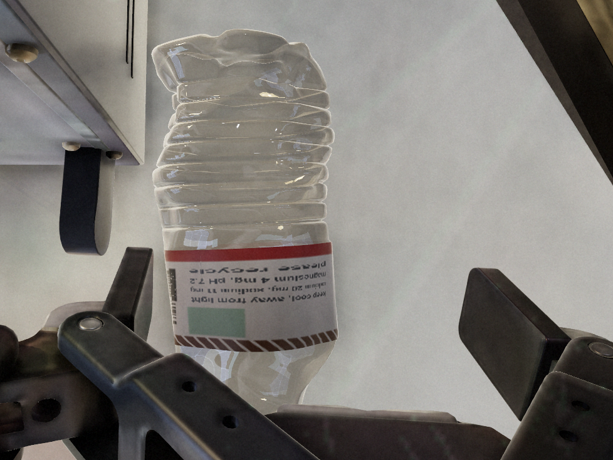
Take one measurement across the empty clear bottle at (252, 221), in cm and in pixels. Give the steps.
Real size ~ 6.8 cm
Edges: (161, 223), (321, 220)
Size in pixels = sqrt((321 - 161)**2 + (223 - 220)**2) = 160 px
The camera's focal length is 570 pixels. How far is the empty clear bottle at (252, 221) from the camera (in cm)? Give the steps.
Depth = focal length * real size / size in pixels = 570 * 6.8 / 160 = 24.2 cm
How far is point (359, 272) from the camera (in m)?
0.28
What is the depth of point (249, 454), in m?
0.07
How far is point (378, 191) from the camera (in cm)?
28.2
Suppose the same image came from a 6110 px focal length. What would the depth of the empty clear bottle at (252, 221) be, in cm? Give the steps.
Depth = focal length * real size / size in pixels = 6110 * 6.8 / 160 = 259.7 cm
